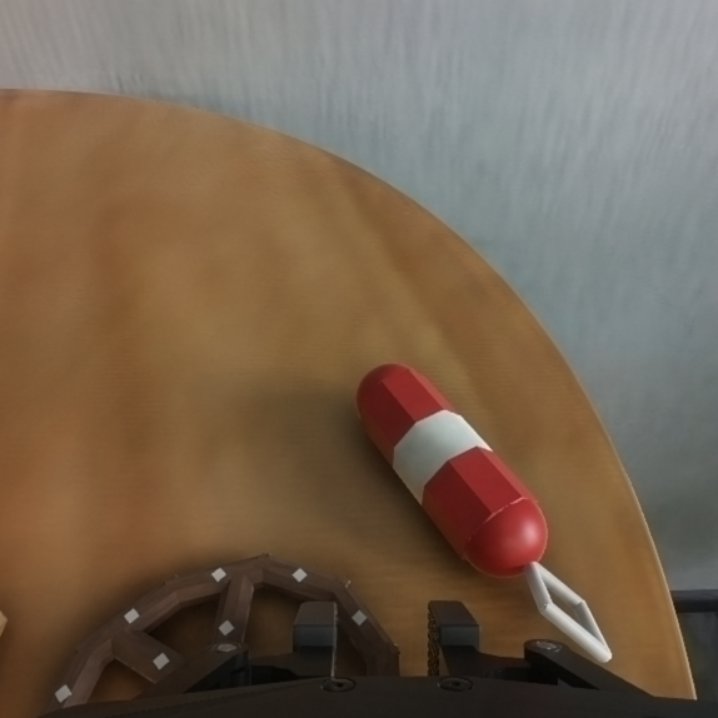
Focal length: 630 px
Need depth of the red rounded cylinder at <445, 483> from the camera. Tell me briefly. Answer: Maybe 157 mm.
Let me know the depth of the pretzel at <210, 584>. Tell me briefly. Answer: Maybe 150 mm.
How far back from the lens is the spot at <619, 535>? Tell me briefly. Answer: Estimated at 168 mm.
Quick one: the spot at <148, 315> nearer the lens than the spot at <637, 533>? Answer: no
Which one is closer to the lens, the spot at <138, 29> or the spot at <523, 217>, in this image? Tell me briefly. Answer: The spot at <138, 29> is closest.
I need the actual distance from the red rounded cylinder at <445, 483> to the pretzel at <210, 584>, not the on-screen one. Tell me briefly. Answer: They're about 62 mm apart.
Depth of the spot at <217, 495> from the viewer? Tell me briefly. Answer: About 176 mm.
Looking at this photo, what's the depth of the spot at <149, 668>? Tell me briefly. Answer: Depth: 137 mm.
